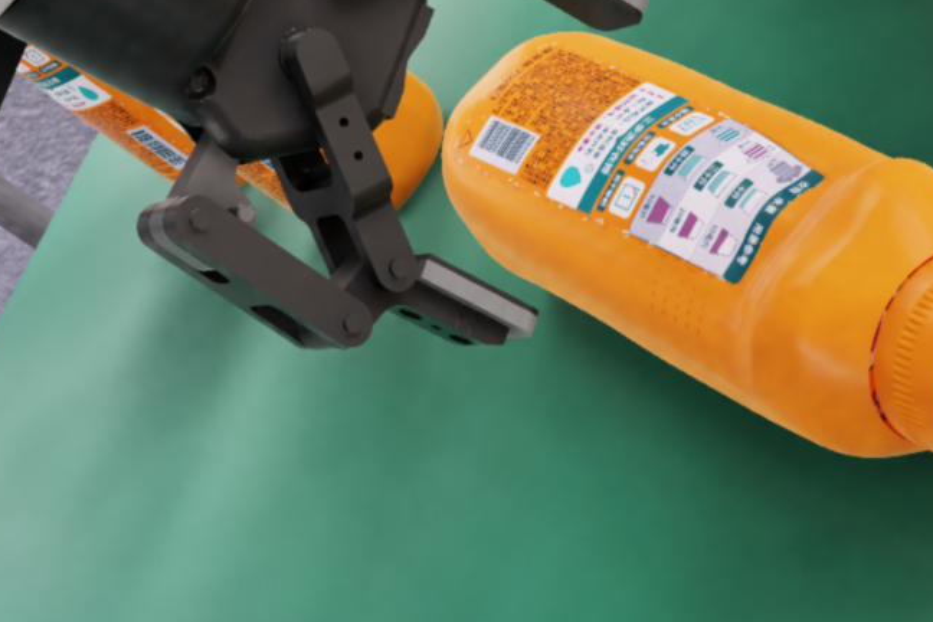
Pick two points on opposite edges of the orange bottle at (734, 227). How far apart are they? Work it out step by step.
Actual size ≈ 8.5 cm
Edges: (665, 359), (795, 113)
Size in pixels = √((795 - 665)² + (359 - 113)²) = 278 px
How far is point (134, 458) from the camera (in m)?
0.987
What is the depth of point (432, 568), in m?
0.780
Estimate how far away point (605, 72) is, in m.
0.748
